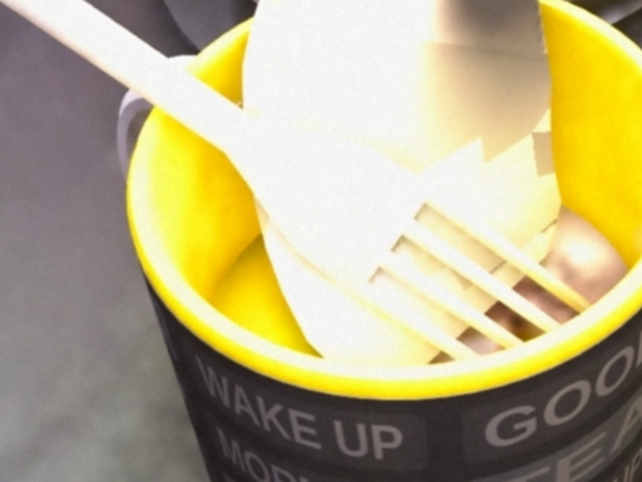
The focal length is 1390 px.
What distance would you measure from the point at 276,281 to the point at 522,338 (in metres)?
0.047

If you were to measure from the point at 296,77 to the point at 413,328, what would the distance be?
45mm

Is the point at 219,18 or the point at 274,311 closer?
the point at 274,311

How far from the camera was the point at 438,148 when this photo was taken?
22.6cm

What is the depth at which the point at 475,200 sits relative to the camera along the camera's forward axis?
22.7cm

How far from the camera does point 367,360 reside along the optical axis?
0.229 meters

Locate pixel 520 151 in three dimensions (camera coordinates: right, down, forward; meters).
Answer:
(0.032, -0.015, 0.225)

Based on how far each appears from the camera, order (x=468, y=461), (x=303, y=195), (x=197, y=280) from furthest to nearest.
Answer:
(x=197, y=280), (x=303, y=195), (x=468, y=461)

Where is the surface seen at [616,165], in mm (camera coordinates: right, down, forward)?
(51, -13, 239)

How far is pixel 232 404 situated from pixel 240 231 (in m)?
0.061

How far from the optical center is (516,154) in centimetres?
22.5

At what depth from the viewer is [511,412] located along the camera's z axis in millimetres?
191

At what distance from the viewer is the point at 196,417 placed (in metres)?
0.227

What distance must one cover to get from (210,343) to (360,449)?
0.026m

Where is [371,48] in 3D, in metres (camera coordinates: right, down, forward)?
(0.008, -0.031, 0.227)

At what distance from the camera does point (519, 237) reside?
0.231 meters

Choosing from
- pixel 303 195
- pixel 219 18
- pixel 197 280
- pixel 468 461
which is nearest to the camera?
pixel 468 461

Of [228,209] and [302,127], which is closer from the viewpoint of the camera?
[302,127]

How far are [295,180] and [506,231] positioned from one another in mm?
37

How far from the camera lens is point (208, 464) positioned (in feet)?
0.793

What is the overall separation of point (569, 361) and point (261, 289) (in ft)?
0.267

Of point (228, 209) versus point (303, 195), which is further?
point (228, 209)

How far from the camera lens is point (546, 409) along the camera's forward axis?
19.4cm
